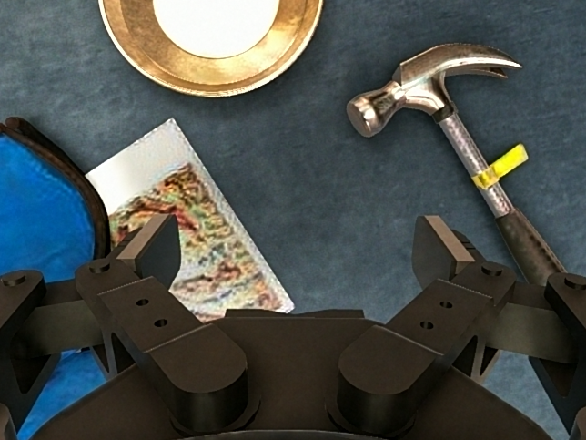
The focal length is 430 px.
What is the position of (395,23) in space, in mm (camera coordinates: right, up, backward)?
(66, 127, -272)

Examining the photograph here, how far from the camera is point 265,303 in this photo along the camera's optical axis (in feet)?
0.879

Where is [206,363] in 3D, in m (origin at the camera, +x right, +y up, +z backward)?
(-0.014, -0.022, -0.067)

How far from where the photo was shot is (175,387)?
0.063 meters

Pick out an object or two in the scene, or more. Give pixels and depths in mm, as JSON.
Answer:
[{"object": "hammer", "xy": [412, 87], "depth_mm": 250}]

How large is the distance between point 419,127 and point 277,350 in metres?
0.222

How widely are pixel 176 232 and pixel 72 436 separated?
9.3cm

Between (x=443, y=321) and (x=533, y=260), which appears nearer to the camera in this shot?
(x=443, y=321)

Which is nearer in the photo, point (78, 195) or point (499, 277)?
point (499, 277)

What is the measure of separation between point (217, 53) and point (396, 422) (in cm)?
25.7

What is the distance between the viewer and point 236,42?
27.2cm

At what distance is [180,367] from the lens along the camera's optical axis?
0.066 meters

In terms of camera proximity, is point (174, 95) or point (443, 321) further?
point (174, 95)

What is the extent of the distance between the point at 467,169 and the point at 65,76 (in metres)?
0.261

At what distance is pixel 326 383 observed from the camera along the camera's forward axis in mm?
75

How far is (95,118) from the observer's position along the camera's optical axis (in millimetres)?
274

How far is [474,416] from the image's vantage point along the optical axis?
6.8cm

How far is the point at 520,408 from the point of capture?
26.6 centimetres
